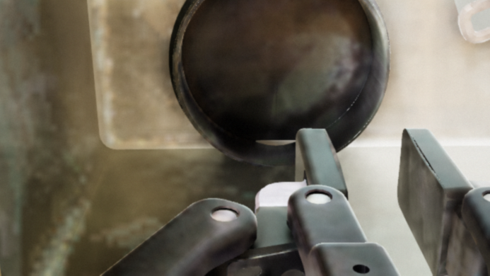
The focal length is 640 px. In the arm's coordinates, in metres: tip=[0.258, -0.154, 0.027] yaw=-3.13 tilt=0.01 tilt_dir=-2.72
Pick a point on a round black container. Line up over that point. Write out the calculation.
Round black container: at (270, 7)
Spot straight below the gripper: (308, 44)
Gap right in the image: about -0.018 m
Gap up in the image: about 0.017 m
Image right, in the arm's axes = (cos(yaw), sin(yaw)) = (cos(-3.13), sin(-3.13)) = (-1.000, -0.012)
Image up, in the arm's axes = (-sin(yaw), cos(yaw)) = (0.012, -1.000)
Move = gap right * image right + gap up * image up = -0.018 * (-1.000, -0.012) + 0.017 * (0.012, -1.000) = (0.018, -0.017) m
Target = tip + move = (0.258, -0.154) + (0.018, -0.017) = (0.276, -0.171) m
Distance to move = sqrt(0.018^2 + (-0.017)^2) = 0.025 m
Already lined up (within 0.02 m)? 0.025 >= 0.02, so no
